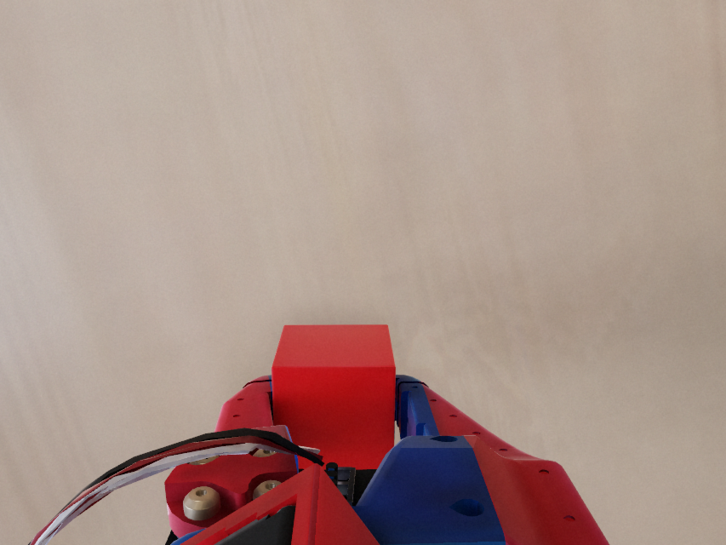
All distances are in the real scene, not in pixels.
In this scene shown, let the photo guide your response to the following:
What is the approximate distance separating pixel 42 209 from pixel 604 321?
0.196 meters

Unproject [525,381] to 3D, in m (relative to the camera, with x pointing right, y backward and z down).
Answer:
(0.058, -0.223, 0.039)

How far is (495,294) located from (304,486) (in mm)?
159

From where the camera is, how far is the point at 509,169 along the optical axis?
0.205 metres

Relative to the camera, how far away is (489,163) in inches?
8.06

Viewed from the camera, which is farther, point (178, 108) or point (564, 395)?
point (564, 395)

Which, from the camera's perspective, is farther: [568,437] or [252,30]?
[568,437]

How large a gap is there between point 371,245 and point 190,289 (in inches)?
2.54

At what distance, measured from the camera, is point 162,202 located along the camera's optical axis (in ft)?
0.678

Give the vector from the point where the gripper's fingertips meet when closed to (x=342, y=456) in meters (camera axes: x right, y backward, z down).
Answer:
(0.001, 0.021, 0.014)

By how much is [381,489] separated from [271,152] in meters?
0.138

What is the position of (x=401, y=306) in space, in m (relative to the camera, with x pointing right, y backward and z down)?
(0.013, -0.216, 0.012)

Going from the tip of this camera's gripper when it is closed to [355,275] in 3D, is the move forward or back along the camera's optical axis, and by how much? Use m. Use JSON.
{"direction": "forward", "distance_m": 0.034}

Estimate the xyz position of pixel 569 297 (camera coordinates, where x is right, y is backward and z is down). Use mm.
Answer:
(71, -216, 9)

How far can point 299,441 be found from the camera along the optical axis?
0.157 meters

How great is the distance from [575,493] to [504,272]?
0.118 metres

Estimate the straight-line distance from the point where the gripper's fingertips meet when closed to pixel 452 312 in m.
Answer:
0.056

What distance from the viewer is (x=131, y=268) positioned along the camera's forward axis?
21.2 cm

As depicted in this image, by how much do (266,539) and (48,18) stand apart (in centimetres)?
19.1

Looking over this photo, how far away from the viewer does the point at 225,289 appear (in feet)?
0.702

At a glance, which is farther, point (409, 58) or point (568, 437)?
point (568, 437)

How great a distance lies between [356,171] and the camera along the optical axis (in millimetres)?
205

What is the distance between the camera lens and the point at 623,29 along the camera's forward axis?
19.5 cm

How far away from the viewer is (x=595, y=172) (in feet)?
0.675

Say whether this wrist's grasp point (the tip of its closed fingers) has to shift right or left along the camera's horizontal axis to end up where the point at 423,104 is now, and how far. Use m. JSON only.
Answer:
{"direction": "right", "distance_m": 0.026}
